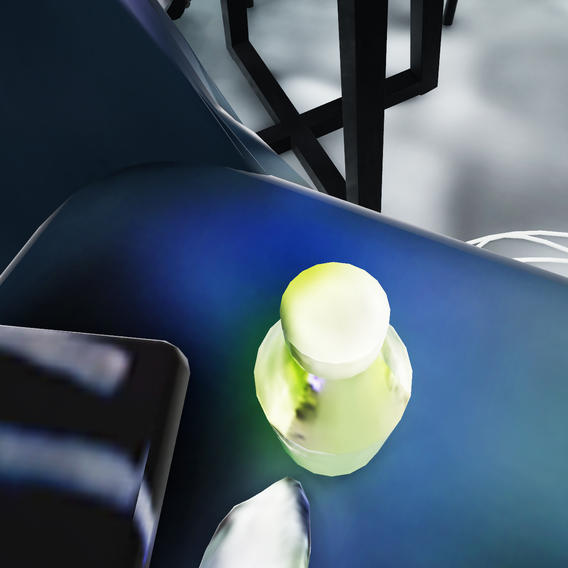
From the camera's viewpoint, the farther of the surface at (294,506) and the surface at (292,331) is the surface at (294,506).
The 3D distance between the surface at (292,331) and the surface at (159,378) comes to 14.5 centimeters.
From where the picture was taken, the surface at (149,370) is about 26.2 centimeters away.
